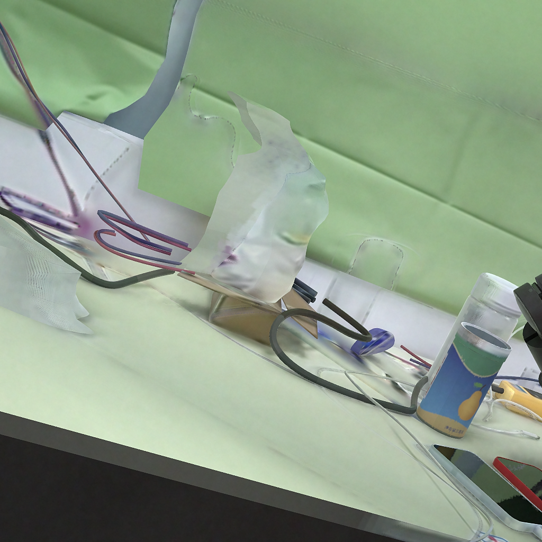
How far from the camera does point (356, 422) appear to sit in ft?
3.935

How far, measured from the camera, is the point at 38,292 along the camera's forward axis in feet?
3.538

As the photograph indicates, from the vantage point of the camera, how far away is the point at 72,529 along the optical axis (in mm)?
1541

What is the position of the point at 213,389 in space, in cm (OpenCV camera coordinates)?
(-5.6, 11.5, 109.6)

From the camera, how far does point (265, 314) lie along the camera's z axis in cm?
130.9

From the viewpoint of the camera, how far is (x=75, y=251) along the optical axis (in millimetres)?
1325

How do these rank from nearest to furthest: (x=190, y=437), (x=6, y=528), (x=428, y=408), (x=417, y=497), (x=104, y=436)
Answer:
(x=104, y=436)
(x=190, y=437)
(x=417, y=497)
(x=428, y=408)
(x=6, y=528)

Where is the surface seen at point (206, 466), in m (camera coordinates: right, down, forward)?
(-0.053, 0.158, 0.920)

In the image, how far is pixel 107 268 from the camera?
1.319m

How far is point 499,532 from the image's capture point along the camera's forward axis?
3.548ft

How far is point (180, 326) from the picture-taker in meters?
1.238

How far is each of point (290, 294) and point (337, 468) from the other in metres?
0.374

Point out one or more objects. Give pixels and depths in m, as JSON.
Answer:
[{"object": "white cased phone", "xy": [518, 516], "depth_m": 1.119}, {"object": "open cardboard box", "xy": [242, 322], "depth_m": 1.307}, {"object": "colourful can", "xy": [472, 376], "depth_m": 1.283}, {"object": "translucent plastic bag", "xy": [56, 301], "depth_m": 1.084}]

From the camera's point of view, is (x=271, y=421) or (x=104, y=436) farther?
(x=271, y=421)

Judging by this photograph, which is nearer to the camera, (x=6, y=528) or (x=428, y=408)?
(x=428, y=408)

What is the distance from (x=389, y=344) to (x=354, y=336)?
0.109m

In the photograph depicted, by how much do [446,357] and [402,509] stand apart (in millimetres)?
316

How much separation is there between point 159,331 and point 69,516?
46.3 cm
